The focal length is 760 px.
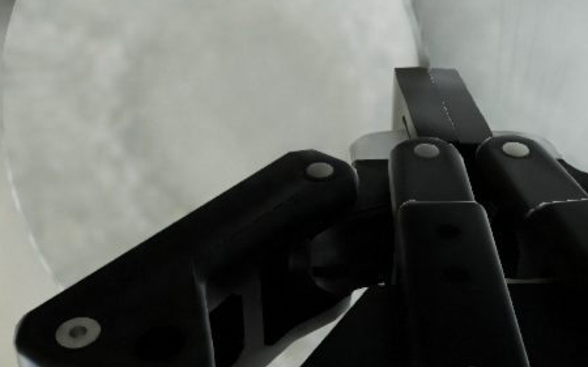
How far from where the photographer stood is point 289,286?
0.130 m

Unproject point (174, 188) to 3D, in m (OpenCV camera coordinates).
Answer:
(-0.037, 0.002, 0.237)

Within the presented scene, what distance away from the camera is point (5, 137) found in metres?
0.230

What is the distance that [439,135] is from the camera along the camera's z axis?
13.5cm

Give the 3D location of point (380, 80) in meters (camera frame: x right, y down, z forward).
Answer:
(0.022, -0.026, 0.194)

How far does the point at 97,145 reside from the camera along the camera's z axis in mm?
241

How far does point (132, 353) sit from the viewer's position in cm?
8.5

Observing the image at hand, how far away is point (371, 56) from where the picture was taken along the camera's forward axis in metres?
0.195

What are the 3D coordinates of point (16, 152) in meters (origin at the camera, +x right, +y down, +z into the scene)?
(-0.085, -0.010, 0.232)

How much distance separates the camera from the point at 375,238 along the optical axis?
12.0 cm

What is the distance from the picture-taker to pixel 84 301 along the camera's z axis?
92mm

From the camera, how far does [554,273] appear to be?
10.4 centimetres
